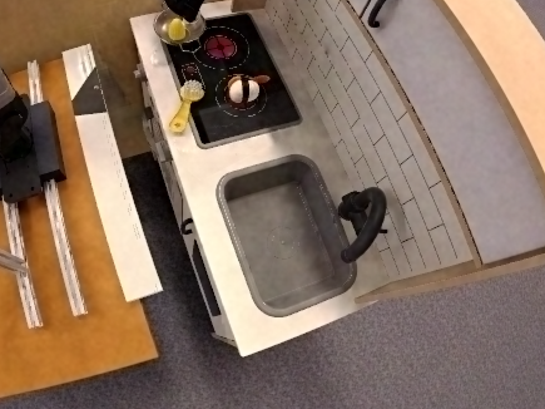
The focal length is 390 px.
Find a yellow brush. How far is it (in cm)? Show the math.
Position in the image: (188, 94)
Edges: (170, 130), (198, 81)
Size in the image = √((198 - 170)² + (130 - 81)²) = 56 px
Physical size ≈ 9.5 cm
Distance from the camera = focal length · physical size / size in the image = 390 · 9.5 / 56 = 66.2 cm
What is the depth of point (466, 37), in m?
0.220
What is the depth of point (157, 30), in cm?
66.7
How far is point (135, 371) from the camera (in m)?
1.088
